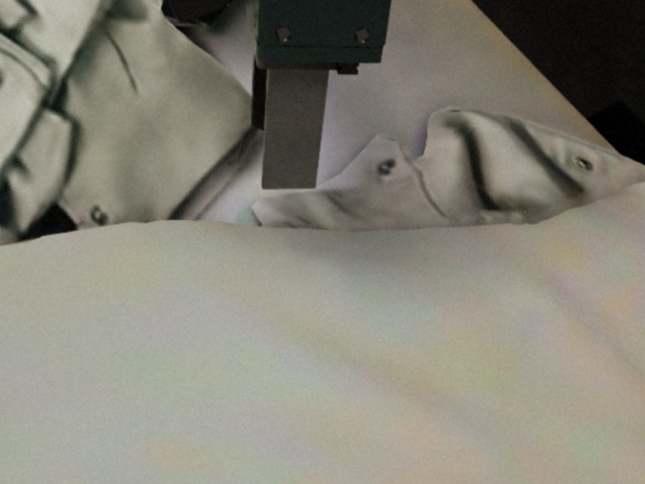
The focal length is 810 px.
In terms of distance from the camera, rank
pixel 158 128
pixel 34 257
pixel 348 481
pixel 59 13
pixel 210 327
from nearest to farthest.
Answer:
pixel 348 481 < pixel 210 327 < pixel 34 257 < pixel 59 13 < pixel 158 128

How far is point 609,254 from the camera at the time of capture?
0.43 meters

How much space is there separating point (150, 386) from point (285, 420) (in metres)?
0.06

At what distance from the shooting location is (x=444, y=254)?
0.43 m

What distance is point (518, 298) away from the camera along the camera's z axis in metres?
0.41

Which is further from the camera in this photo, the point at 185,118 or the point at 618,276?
the point at 185,118

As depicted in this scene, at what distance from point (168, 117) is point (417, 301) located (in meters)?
0.18

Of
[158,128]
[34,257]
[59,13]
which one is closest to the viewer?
[34,257]

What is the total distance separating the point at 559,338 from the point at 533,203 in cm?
9.4

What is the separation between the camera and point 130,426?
35.0 centimetres

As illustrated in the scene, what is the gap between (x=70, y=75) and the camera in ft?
1.36

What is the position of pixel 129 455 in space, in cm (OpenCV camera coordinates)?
(-8.0, 8.9, 34.3)

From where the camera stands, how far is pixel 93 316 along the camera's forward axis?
380 millimetres

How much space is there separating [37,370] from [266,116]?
0.15 metres

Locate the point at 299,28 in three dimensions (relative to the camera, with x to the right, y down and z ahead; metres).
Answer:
(-0.007, -0.070, 0.268)

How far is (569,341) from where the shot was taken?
1.283 feet

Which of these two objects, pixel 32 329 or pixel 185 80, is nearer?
pixel 32 329

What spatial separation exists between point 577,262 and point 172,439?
0.743 ft

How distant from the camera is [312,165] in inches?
14.05

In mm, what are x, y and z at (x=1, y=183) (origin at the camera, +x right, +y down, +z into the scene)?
(-160, -29, 411)

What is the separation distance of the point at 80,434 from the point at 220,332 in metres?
0.07

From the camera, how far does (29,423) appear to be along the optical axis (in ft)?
1.16

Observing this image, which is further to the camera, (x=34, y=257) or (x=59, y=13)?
(x=59, y=13)
